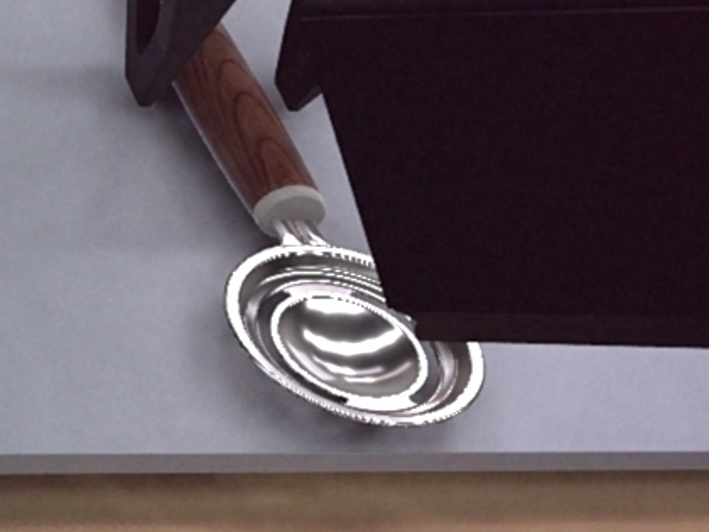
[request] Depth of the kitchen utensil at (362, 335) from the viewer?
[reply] 107.7 centimetres
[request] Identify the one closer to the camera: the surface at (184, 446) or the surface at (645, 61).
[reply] The surface at (645, 61)
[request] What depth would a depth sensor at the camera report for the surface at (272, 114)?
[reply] 111.1 centimetres
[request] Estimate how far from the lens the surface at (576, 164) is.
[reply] 70.6 centimetres
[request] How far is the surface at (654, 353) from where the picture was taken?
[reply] 112.3 centimetres
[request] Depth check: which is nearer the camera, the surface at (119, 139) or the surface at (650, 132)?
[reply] The surface at (650, 132)
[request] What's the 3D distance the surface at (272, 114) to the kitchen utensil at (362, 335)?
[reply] 7.4 centimetres
